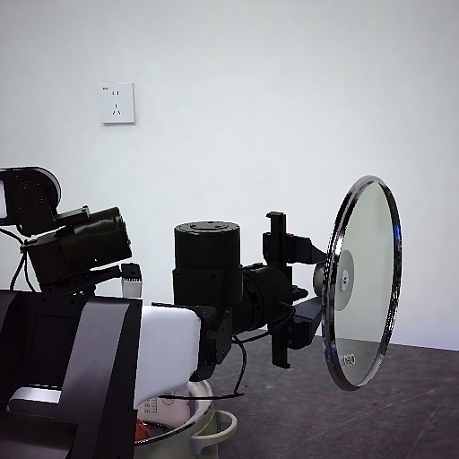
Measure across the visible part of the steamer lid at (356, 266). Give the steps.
Physical size ≈ 22.4 cm
Edges: (351, 391), (361, 177)
Apparent size = √((361 - 351)² + (391 - 177)²) = 214 px
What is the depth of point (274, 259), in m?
0.667
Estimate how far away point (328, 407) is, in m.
1.032
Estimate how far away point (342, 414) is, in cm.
100.7
